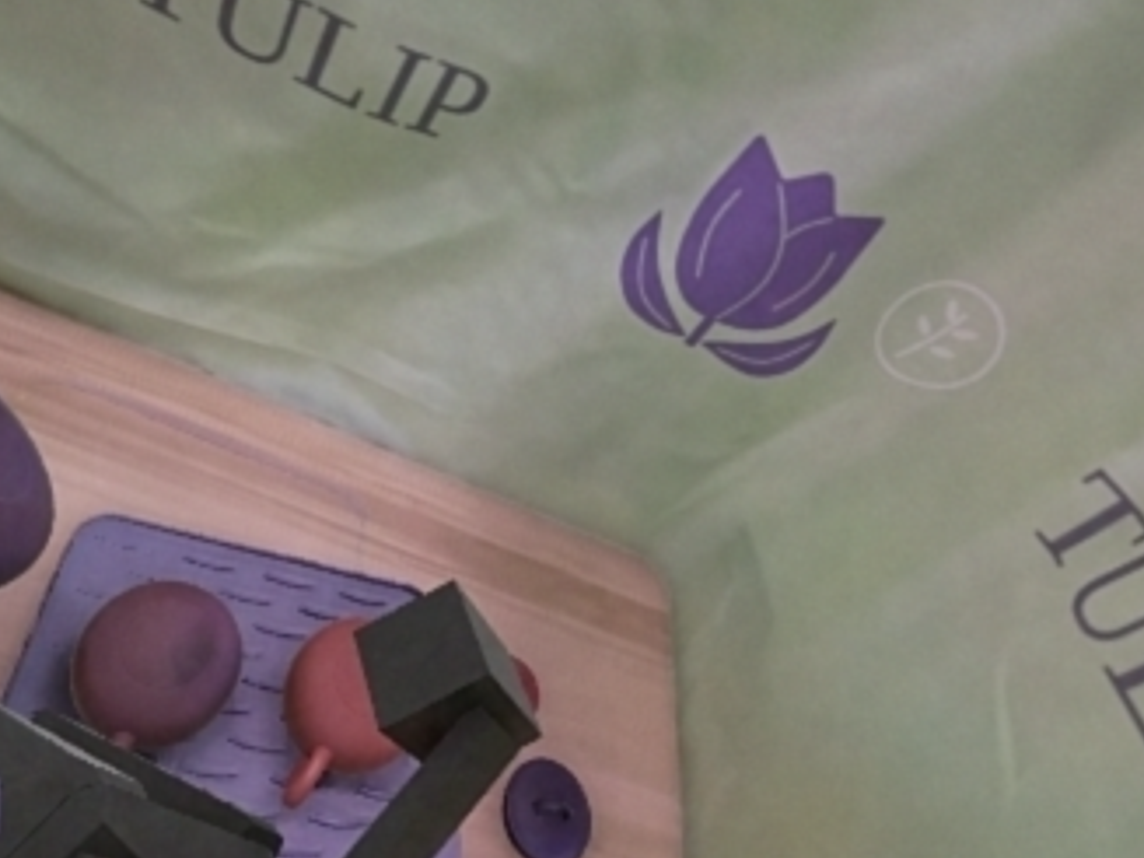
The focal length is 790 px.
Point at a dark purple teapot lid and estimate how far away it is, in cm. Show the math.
Position in the image: (551, 828)
Opposite edges: (511, 779), (584, 852)
Size in the image = sqrt((584 - 511)^2 + (852 - 779)^2) = 103 px
Physical size ≈ 5.9 cm
Distance from the camera = focal length * physical size / size in the image = 790 * 5.9 / 103 = 45.3 cm
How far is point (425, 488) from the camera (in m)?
0.601
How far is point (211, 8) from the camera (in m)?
0.373
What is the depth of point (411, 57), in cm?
39.0
